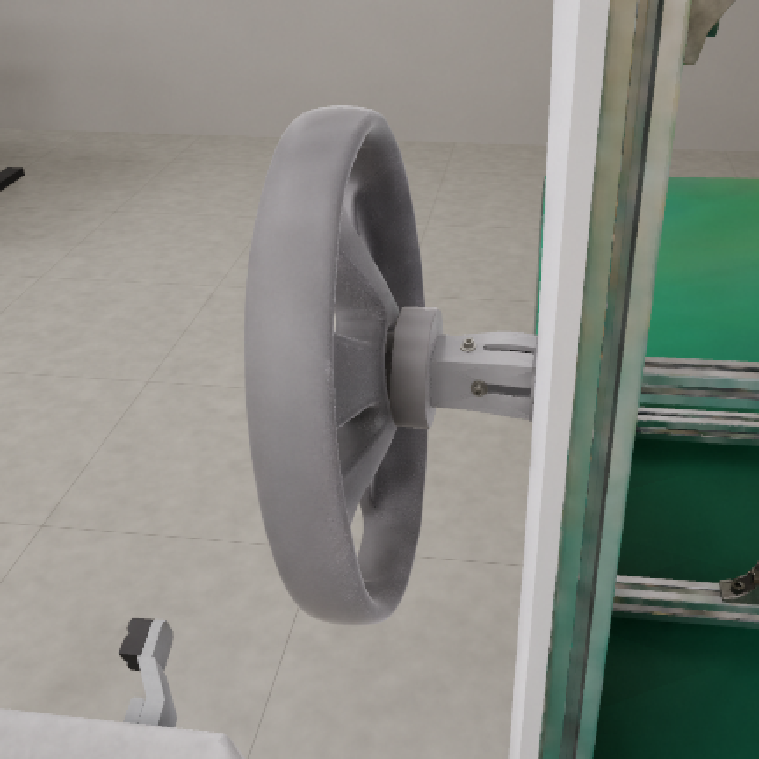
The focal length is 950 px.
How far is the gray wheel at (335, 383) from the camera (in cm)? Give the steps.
Actual span ≈ 25.9 cm
Endpoints: (328, 107), (342, 625)
Span in the image = √((342 − 328)² + (625 − 107)²) = 518 px
Distance = focal length × actual span / span in the image = 950 × 25.9 / 518 = 47.5 cm
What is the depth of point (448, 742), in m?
1.541
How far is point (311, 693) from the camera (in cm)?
162.9
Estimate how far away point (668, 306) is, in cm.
101.2
